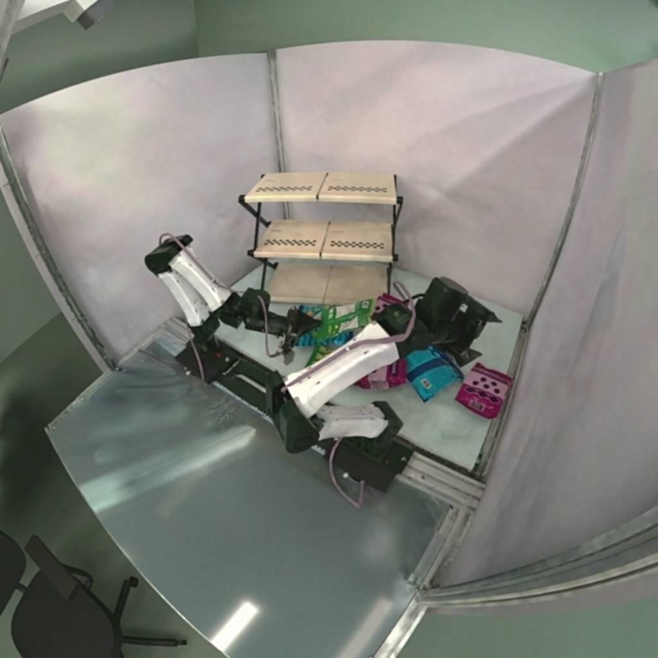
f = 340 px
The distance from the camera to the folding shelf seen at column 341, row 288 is 1295 mm.
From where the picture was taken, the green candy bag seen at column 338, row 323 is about 933 mm away.
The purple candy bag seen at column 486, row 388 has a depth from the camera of 881 mm.
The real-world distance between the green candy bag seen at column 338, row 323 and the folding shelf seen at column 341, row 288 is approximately 389 mm.
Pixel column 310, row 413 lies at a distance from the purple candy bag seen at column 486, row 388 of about 593 mm.
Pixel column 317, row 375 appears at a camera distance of 517 mm.
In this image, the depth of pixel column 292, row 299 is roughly 1269 mm.
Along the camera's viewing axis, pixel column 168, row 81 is 832 mm out.
